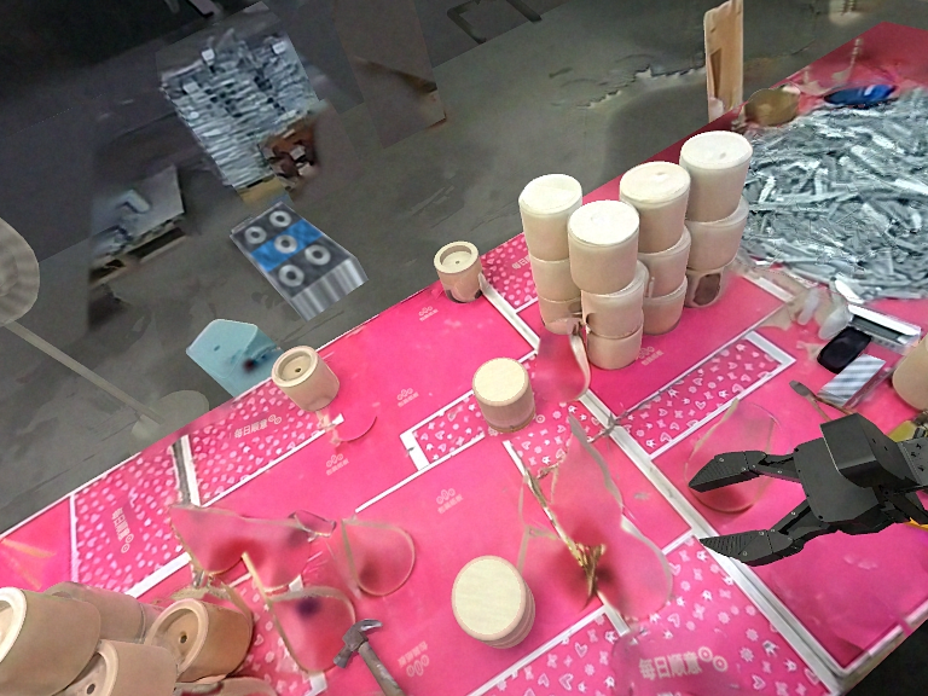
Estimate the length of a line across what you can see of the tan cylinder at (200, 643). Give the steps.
True span ≈ 17.5 cm
Edges: (148, 630), (243, 655)
Span in the image = √((243 − 148)² + (655 − 630)²) = 98 px
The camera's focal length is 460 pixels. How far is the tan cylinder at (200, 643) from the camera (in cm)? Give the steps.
Distance from the camera = focal length × true span / span in the image = 460 × 17.5 / 98 = 82.1 cm
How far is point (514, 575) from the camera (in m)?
0.760
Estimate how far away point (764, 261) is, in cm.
118.7
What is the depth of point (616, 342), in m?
1.016
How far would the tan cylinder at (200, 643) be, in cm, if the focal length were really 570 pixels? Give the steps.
Distance from the camera = focal length × true span / span in the image = 570 × 17.5 / 98 = 101.8 cm
